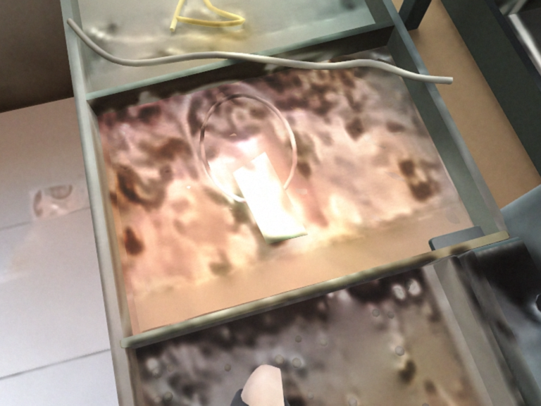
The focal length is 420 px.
The surface at (170, 19) lies at a distance from the pale rounded wedge at (268, 392) of about 7.5 in.
Depth-wise, of the surface at (154, 288) and the pale rounded wedge at (268, 392), the nearer is the pale rounded wedge at (268, 392).
In the real scene, the surface at (339, 22) and the surface at (366, 71) are separated by 1.3 in, point to point.
Along the camera's viewing axis, the surface at (170, 19) is 8.4 in out.
Seen from the camera, the surface at (408, 158) lies at a depth of 7.4 in.
Judging by eye, the surface at (113, 189) is 7.0 in from the camera.
